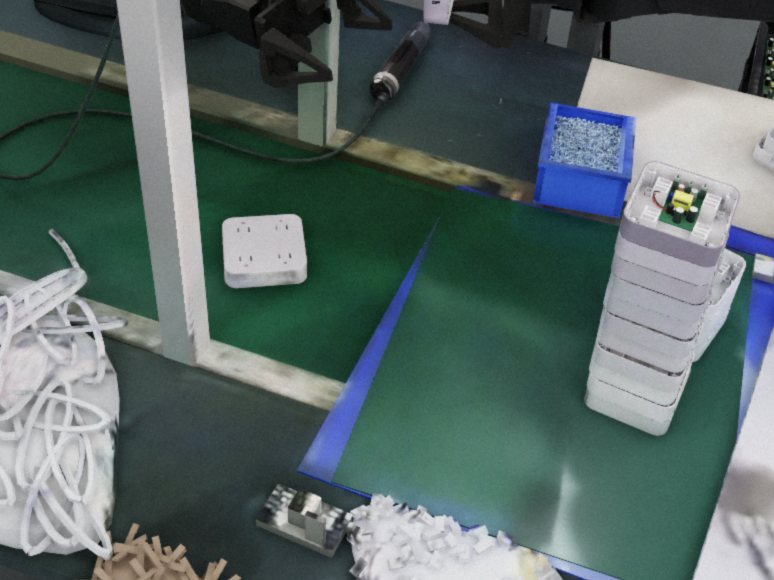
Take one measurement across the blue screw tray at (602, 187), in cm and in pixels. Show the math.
Real span ≈ 11.5 cm
Edge pixels: (540, 152), (631, 168)
Span in the image = √((631 − 540)² + (168 − 152)²) = 92 px
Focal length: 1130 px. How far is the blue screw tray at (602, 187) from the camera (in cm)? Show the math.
Distance = focal length × real span / span in the image = 1130 × 11.5 / 92 = 141.2 cm
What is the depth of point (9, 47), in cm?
156.0
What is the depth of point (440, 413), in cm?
117.2
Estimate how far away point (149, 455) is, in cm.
110.6
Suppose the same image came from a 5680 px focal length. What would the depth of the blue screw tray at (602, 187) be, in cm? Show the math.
Distance = focal length × real span / span in the image = 5680 × 11.5 / 92 = 710.0 cm
